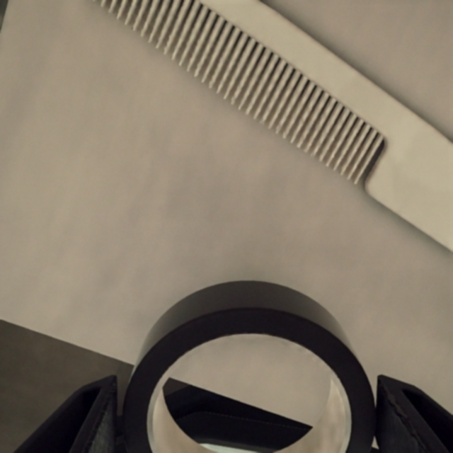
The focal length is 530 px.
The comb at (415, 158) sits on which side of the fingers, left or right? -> right
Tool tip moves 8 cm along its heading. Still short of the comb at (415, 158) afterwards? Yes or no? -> No.
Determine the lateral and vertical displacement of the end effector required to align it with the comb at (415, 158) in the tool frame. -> Right 5.1 cm, up 4.7 cm.
